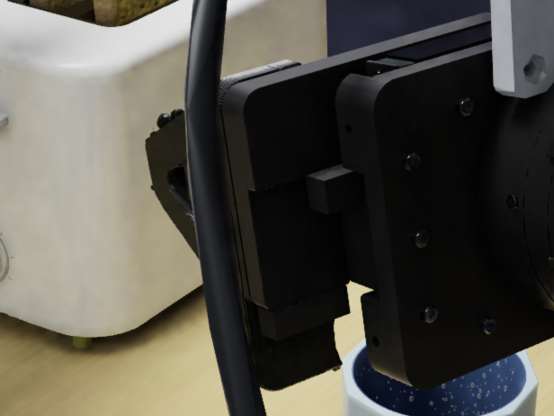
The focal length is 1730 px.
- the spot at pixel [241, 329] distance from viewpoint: 29.5 centimetres
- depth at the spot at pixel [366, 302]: 35.1 centimetres
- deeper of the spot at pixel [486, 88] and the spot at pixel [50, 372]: the spot at pixel [50, 372]
